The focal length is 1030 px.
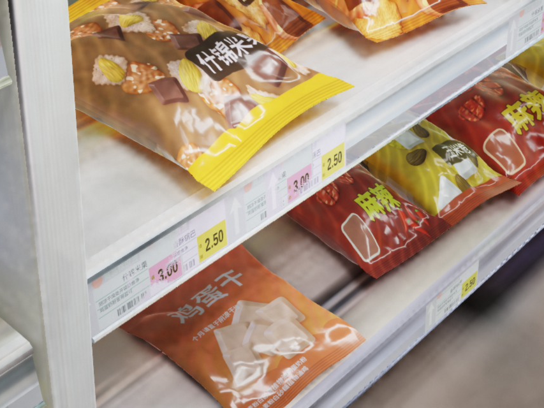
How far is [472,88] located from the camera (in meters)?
1.095

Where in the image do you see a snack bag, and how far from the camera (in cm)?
(177, 60), 60.3 cm

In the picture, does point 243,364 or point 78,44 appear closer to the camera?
point 78,44

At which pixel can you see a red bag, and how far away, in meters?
(364, 234), 0.931 meters

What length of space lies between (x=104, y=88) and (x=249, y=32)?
0.121 metres

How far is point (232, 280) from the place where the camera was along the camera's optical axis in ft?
2.949

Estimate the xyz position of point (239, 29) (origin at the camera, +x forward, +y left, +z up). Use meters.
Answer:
(0.669, 0.021, 0.113)

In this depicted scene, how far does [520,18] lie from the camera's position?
2.541ft

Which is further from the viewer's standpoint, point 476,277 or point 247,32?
point 476,277

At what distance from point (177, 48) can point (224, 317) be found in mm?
318

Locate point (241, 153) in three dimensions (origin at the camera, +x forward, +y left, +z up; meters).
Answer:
(0.579, 0.017, 0.028)

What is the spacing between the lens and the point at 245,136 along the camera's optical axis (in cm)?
59.0

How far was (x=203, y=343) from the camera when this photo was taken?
33.27 inches

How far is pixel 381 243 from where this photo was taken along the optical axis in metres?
0.936

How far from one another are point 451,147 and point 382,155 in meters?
0.068

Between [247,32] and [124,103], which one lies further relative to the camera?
[247,32]

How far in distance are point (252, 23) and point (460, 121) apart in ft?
1.462

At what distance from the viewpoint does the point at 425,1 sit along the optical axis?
71.1 centimetres

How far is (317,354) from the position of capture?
0.853m
